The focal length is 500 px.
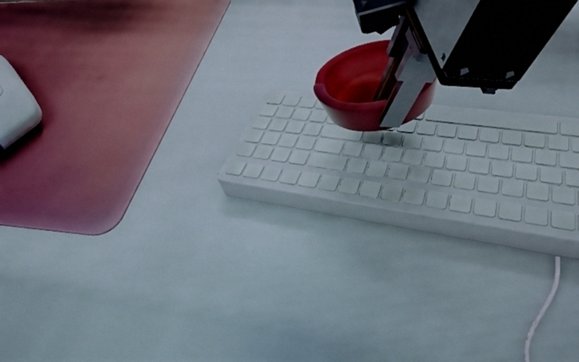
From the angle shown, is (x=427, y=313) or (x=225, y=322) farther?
(x=225, y=322)

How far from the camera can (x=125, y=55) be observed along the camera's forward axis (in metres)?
0.659

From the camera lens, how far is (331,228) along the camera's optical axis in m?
0.435

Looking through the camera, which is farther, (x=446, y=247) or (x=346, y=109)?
(x=446, y=247)

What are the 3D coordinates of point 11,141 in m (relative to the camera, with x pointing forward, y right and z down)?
(0.566, -0.313, -0.045)

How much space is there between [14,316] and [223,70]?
0.340 meters

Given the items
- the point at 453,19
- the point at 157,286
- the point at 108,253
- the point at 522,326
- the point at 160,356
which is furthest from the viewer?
the point at 108,253

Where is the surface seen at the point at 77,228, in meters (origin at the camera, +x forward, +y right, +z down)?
(0.488, -0.206, 0.047)

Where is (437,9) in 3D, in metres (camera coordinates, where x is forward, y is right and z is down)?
(0.266, 0.078, -0.091)

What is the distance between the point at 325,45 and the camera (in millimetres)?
595

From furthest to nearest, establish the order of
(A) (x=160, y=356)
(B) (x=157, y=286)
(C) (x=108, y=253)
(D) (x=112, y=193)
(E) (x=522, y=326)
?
(D) (x=112, y=193)
(C) (x=108, y=253)
(B) (x=157, y=286)
(A) (x=160, y=356)
(E) (x=522, y=326)

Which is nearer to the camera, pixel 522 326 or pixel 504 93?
pixel 522 326

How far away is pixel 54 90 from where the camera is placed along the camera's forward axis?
639mm

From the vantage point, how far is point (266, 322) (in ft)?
1.291

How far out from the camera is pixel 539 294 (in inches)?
14.44

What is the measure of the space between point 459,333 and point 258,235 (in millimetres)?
183

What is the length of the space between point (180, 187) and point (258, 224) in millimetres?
98

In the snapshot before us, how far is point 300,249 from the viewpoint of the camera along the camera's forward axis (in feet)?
1.406

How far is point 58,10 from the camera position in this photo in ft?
2.522

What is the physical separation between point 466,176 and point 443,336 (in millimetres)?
131

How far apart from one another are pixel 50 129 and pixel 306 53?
0.315m

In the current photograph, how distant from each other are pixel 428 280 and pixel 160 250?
234 millimetres

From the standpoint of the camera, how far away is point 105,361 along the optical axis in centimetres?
39.9
